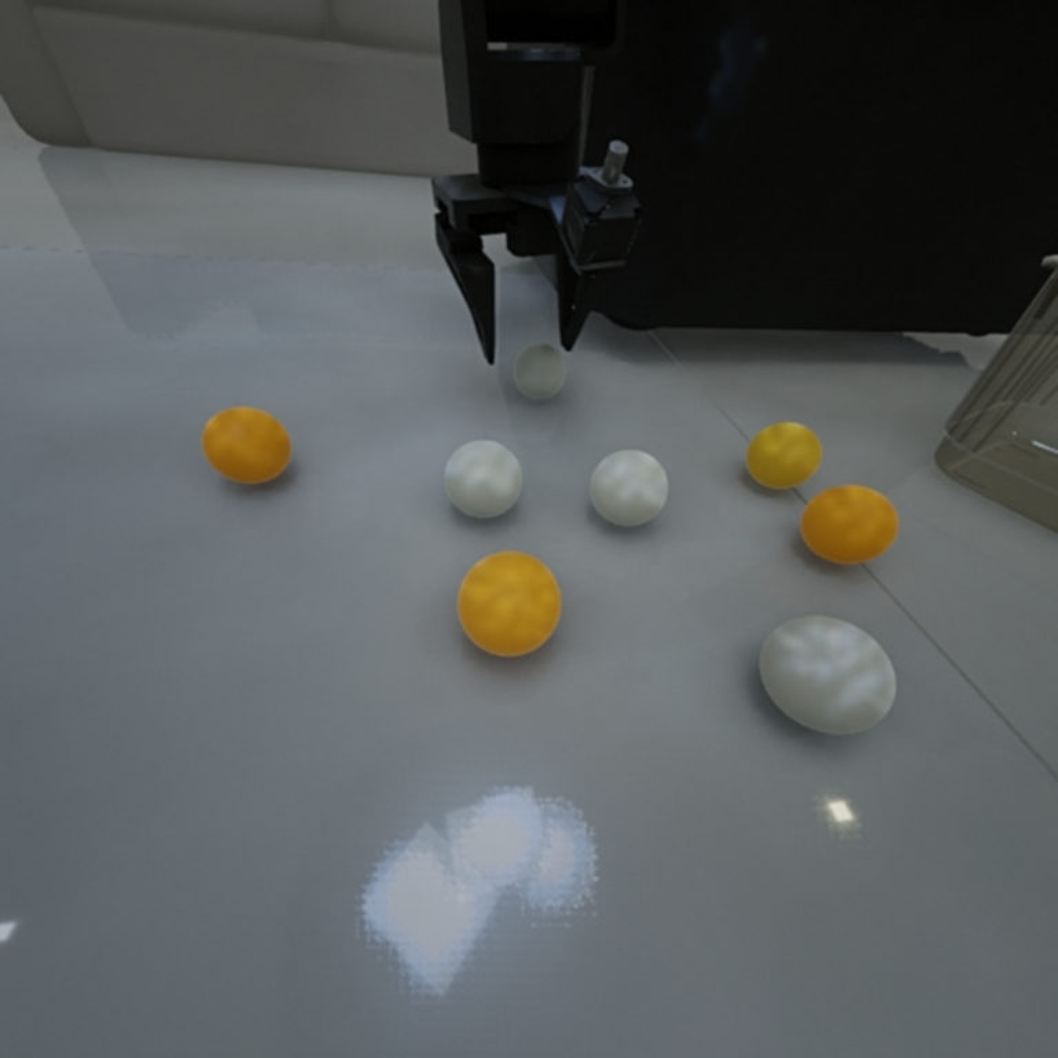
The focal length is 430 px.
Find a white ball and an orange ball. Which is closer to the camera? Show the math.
White ball: at (836, 682), depth ≈ 13.8 cm
Orange ball: at (838, 539), depth ≈ 20.8 cm
Depths: 13.8 < 20.8
Answer: white ball
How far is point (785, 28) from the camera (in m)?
0.264
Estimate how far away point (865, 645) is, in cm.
14.2
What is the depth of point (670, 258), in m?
0.342
